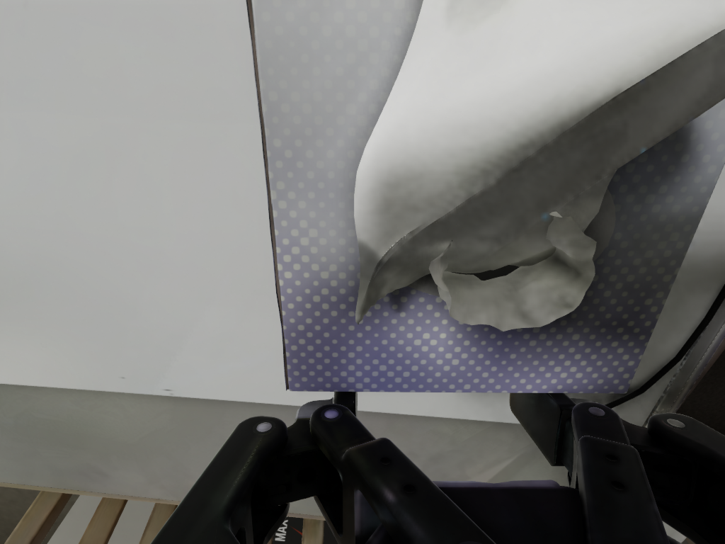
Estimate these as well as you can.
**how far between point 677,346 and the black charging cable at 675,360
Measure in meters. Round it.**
Around 0.01 m, point to point.

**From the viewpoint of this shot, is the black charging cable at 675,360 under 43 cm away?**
Yes

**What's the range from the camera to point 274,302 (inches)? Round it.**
The depth is 10 in.

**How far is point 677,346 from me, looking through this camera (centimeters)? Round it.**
That's 27 cm.

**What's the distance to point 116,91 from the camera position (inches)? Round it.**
Roughly 8 in.

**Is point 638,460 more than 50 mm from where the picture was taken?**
Yes

